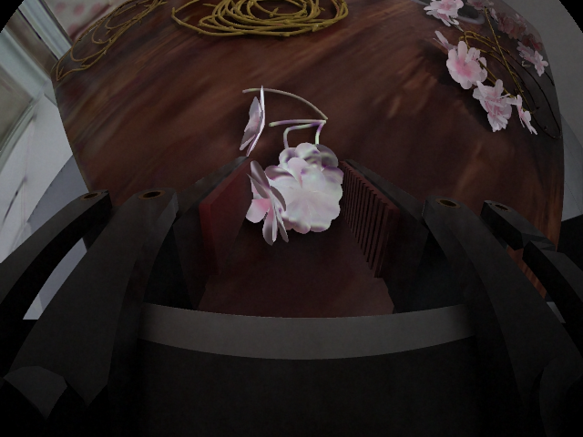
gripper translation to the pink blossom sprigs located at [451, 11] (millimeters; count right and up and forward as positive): 199, 203, 139
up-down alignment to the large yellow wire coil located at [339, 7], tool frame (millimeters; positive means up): 165
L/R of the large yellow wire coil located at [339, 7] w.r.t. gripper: right
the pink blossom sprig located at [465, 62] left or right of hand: right
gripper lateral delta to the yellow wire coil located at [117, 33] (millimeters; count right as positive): -220
